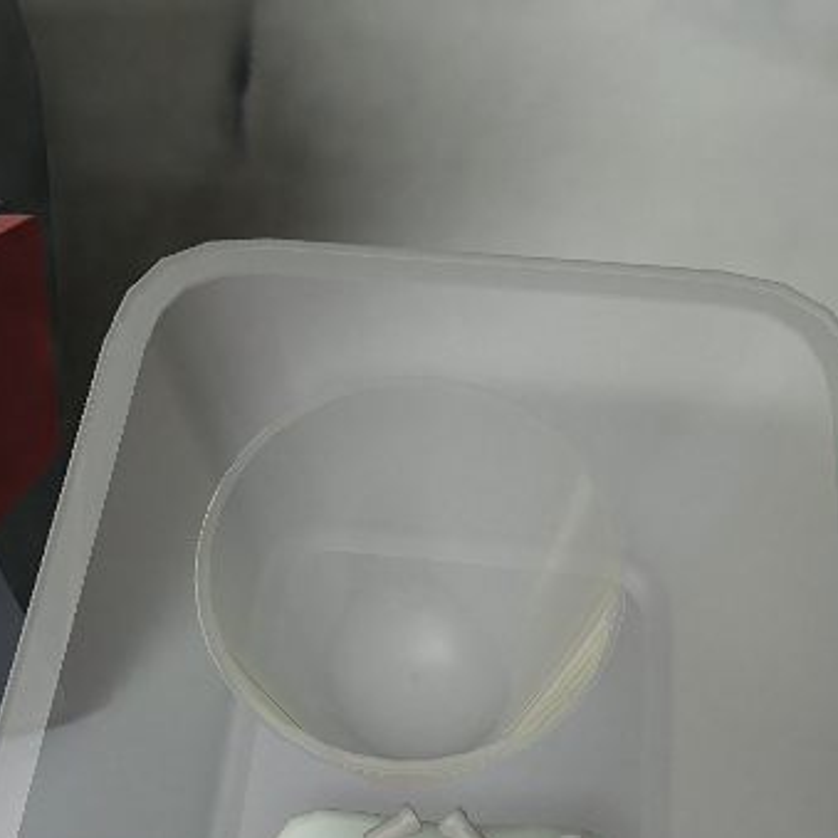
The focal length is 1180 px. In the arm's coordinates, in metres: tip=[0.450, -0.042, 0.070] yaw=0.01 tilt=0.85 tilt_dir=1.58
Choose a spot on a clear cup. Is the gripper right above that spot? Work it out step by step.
Clear cup: pixel (490, 621)
Going straight down, the gripper lands at: (439, 718)
Offset right in the picture ~ 0.010 m
Offset up in the picture ~ 0.020 m
Picture right, in the arm's axes = (cos(yaw), sin(yaw)) = (cos(0.01), sin(0.01)) = (1.000, 0.010)
Picture up, in the arm's axes = (-sin(yaw), cos(yaw)) = (-0.010, 1.000)
Move = offset right * picture right + offset up * picture up = 0.010 * (1.000, 0.010) + 0.020 * (-0.010, 1.000) = (0.010, 0.020) m
New position = tip + move = (0.450, -0.042) + (0.010, 0.020) = (0.460, -0.022) m
Distance to move = sqrt(0.010**2 + 0.020**2) = 0.022 m
Lined up (within 0.02 m)? 0.022 >= 0.02, so no
